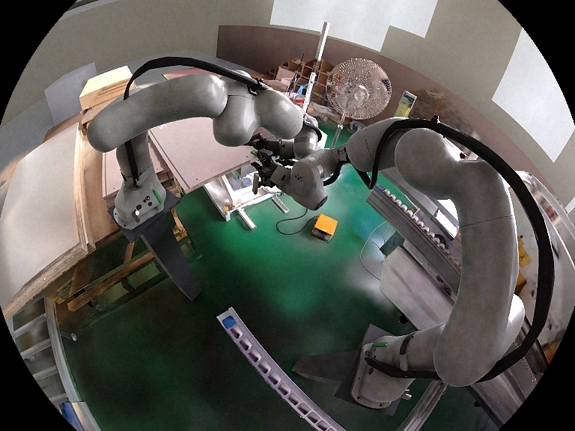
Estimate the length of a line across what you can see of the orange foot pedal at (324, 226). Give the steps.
Real size ≈ 21.6 cm
Edges: (319, 239), (329, 217)
Apparent size = sqrt((329 - 319)^2 + (239 - 217)^2) = 24 px
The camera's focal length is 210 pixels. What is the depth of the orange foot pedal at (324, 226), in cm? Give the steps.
Depth = focal length * real size / apparent size = 210 * 21.6 / 24 = 189.0 cm
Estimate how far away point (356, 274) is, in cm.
167.1
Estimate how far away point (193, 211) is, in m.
1.78
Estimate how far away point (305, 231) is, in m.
1.87
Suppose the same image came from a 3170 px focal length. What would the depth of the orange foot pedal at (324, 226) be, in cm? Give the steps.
Depth = focal length * real size / apparent size = 3170 * 21.6 / 24 = 2853.0 cm
